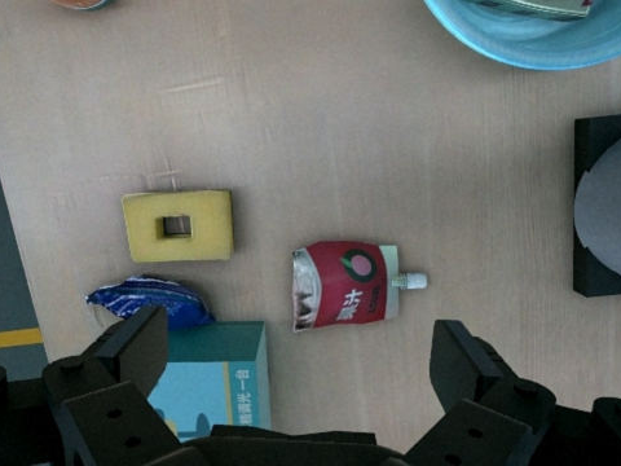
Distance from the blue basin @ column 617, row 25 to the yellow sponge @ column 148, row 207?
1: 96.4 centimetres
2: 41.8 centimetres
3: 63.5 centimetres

2

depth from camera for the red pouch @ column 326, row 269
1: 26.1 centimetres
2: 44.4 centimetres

2

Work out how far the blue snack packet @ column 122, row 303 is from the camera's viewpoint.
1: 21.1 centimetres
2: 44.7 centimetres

2

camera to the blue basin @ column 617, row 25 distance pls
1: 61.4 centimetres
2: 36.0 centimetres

2

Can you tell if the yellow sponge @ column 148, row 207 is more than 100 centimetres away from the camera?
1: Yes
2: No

2

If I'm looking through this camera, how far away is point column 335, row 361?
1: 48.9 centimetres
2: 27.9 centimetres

1

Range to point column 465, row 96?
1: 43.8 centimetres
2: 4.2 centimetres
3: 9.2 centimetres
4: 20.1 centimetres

1

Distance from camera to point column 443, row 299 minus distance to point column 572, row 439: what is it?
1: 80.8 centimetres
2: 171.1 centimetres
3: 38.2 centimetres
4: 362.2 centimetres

3

